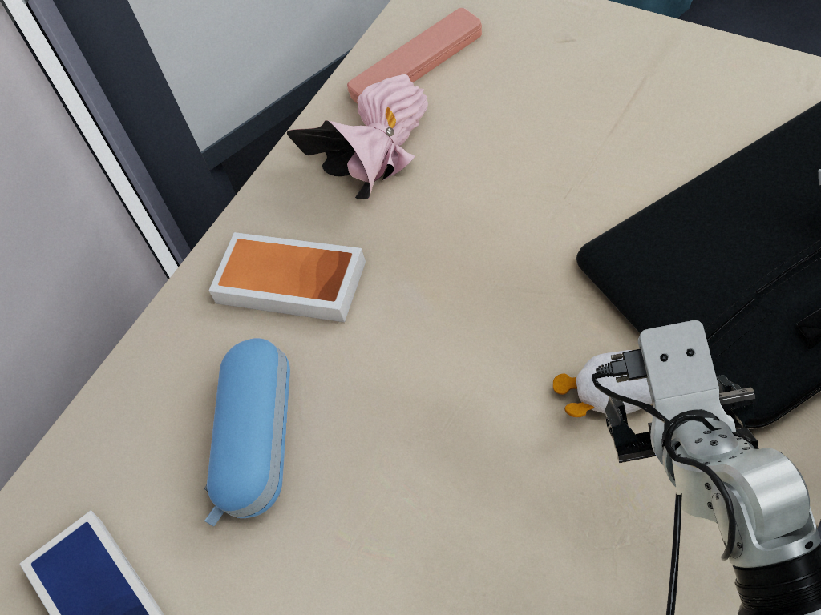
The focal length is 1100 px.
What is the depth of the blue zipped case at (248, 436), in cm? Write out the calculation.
Real size ≈ 19.9 cm
Endpoints: (239, 518), (259, 337)
Size in the image = √((259 − 239)² + (518 − 337)²) = 182 px
Distance from the camera = focal length × real size ÷ size in the image = 1100 × 19.9 ÷ 182 = 120.3 cm
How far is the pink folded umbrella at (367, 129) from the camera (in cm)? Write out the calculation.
Real size ≈ 15.9 cm
Endpoints: (323, 168), (418, 87)
Size in the image = √((418 − 323)² + (168 − 87)²) = 125 px
Distance from the camera = focal length × real size ÷ size in the image = 1100 × 15.9 ÷ 125 = 139.9 cm
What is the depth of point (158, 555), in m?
1.160
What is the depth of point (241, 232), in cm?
138.8
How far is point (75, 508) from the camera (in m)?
1.208
